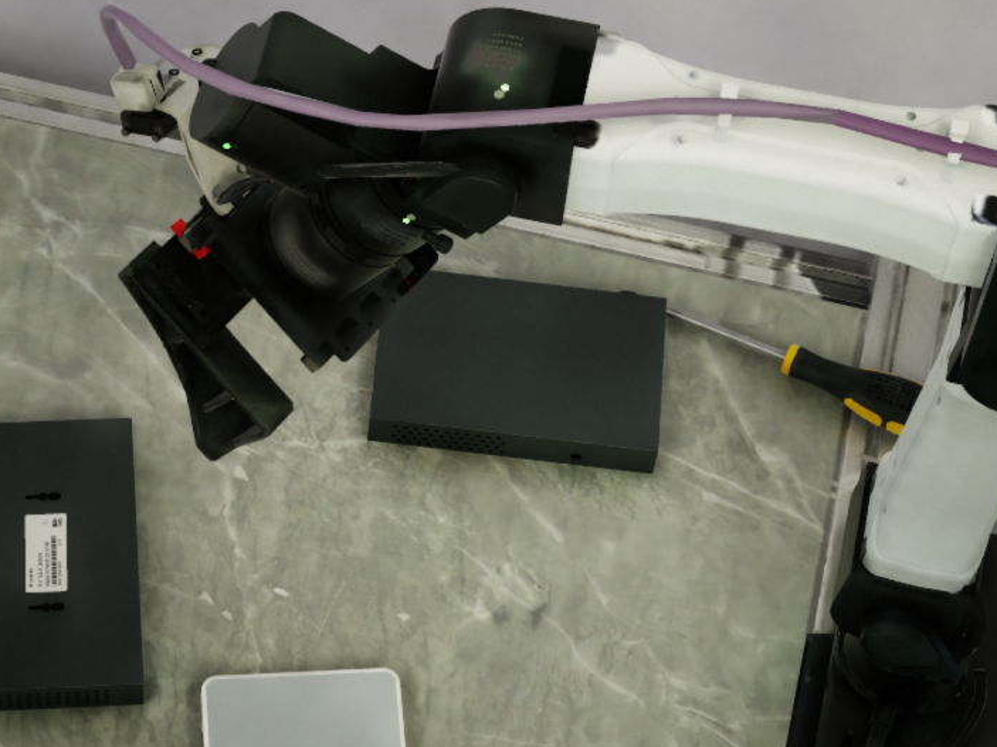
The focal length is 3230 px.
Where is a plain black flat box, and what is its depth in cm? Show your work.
Position in the image: (454, 396)
Edges: (376, 352), (661, 386)
Size in the image = sqrt((661 - 376)**2 + (386 - 352)**2) = 287 px
Actual size ~ 15.9 cm
Distance = focal length * actual size / size in the image = 3230 * 15.9 / 287 = 178.9 cm
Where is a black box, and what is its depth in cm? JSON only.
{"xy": [30, 597], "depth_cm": 169.5}
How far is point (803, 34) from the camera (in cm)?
175.5
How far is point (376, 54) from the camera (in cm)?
138.4
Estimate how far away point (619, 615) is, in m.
1.738
